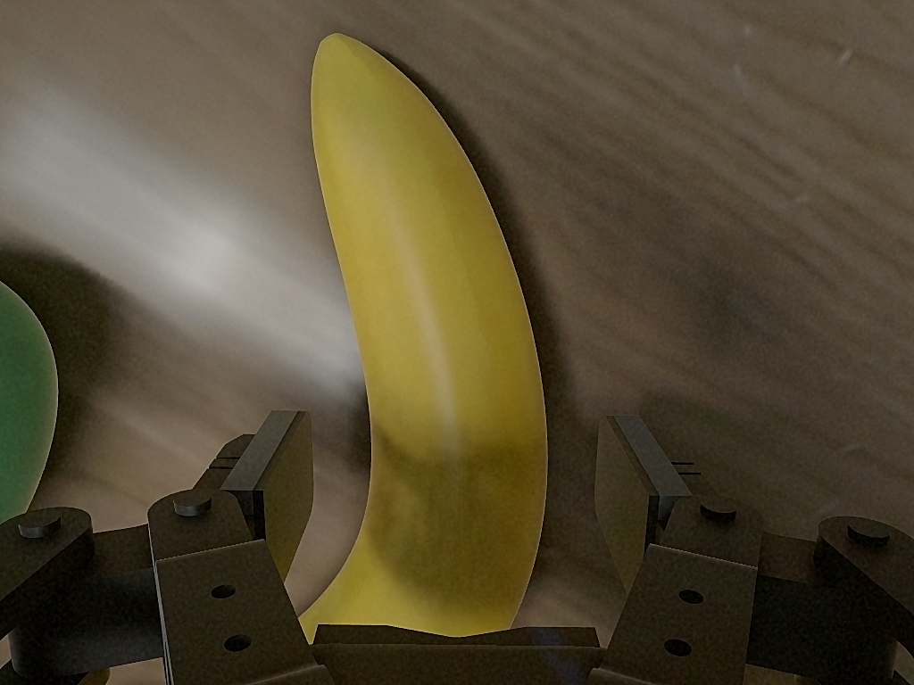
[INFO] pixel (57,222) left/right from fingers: 88 mm to the left
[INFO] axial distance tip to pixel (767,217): 35 mm
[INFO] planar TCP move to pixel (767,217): 70 mm to the right, 44 mm up
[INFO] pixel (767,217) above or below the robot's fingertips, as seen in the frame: above
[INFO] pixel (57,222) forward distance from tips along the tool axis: 33 mm
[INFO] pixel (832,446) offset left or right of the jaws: 89 mm to the right
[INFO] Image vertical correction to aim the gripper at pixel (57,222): up
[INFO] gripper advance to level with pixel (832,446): 29 mm
